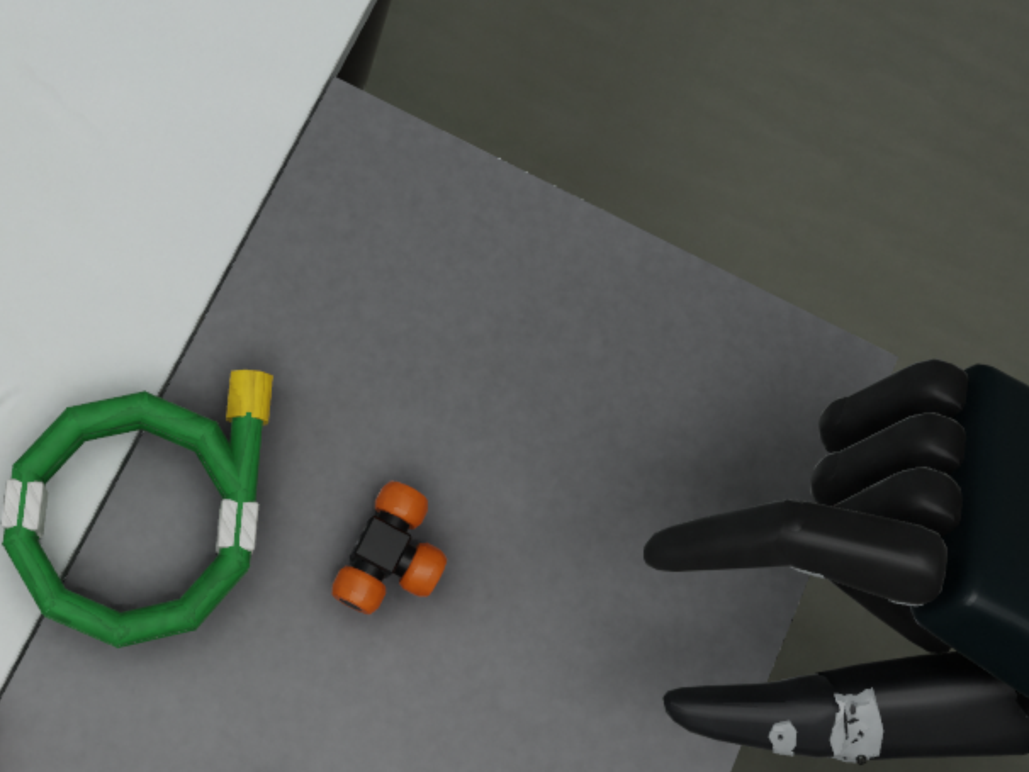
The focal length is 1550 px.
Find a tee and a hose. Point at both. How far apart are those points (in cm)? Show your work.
Tee: pixel (387, 530), depth ≈ 54.4 cm
Hose: pixel (97, 421), depth ≈ 53.9 cm
Offset across the image ≈ 10.8 cm
Depth offset = 54.4 - 53.9 = 0.5 cm
Total distance = √(offset across the image² + depth offset²) = √(10.8² + 0.5²) = 10.8 cm
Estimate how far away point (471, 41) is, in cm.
142.2
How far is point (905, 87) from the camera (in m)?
1.454
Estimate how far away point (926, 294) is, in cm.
140.8
